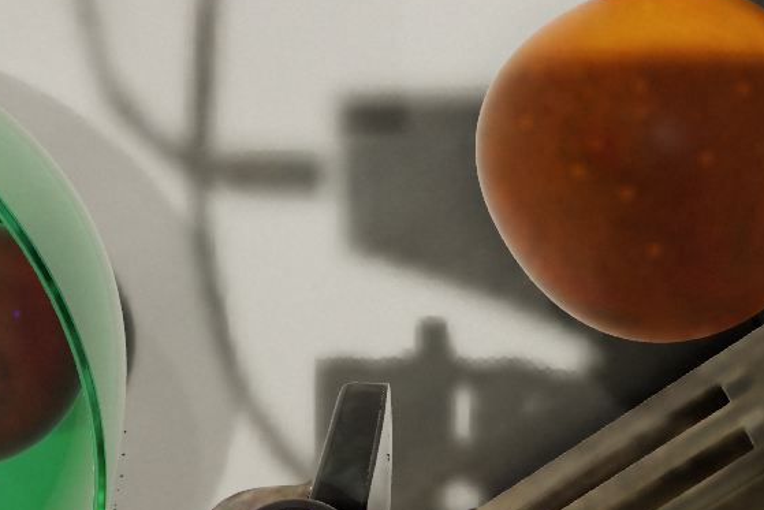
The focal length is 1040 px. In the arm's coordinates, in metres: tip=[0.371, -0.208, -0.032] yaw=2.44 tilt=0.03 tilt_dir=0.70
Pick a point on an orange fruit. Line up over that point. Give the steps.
Orange fruit: at (664, 160)
Spot straight below the gripper: (631, 329)
Gap right in the picture ≈ 0.000 m
Gap up in the picture ≈ 0.038 m
Picture right, in the arm's axes = (cos(yaw), sin(yaw)) = (cos(2.44), sin(2.44)) = (-0.764, 0.645)
Picture up, in the arm's axes = (-sin(yaw), cos(yaw)) = (-0.645, -0.764)
Move = gap right * picture right + gap up * picture up = 0.000 * (-0.764, 0.645) + 0.038 * (-0.645, -0.764) = (-0.025, -0.029) m
Goal = tip + move = (0.371, -0.208) + (-0.025, -0.029) = (0.346, -0.237) m
Length of the move = sqrt((-0.025)^2 + (-0.029)^2) = 0.038 m
Lined up already (within 0.02 m)? 0.038 >= 0.02, so no
